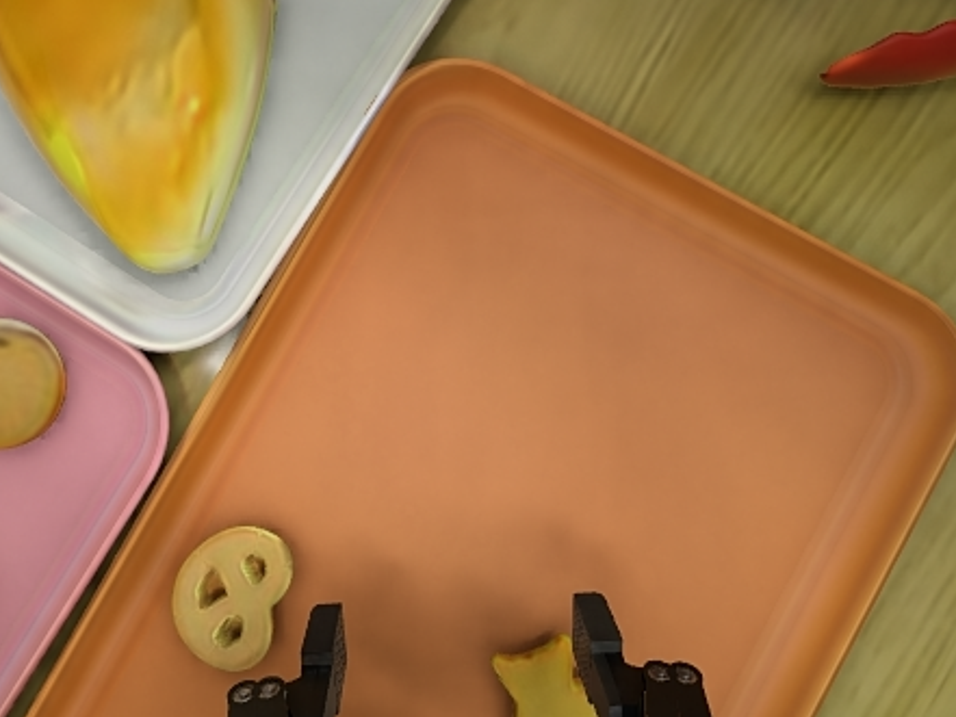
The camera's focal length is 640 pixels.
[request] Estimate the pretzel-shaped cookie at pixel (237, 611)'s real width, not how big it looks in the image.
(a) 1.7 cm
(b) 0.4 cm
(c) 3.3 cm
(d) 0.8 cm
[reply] (c) 3.3 cm
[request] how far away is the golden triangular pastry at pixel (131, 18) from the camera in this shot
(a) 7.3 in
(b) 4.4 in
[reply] (a) 7.3 in
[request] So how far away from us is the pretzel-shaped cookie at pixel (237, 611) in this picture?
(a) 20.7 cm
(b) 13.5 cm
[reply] (a) 20.7 cm
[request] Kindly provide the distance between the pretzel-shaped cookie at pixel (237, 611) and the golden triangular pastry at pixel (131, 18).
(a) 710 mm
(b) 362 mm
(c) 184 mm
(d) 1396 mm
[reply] (c) 184 mm
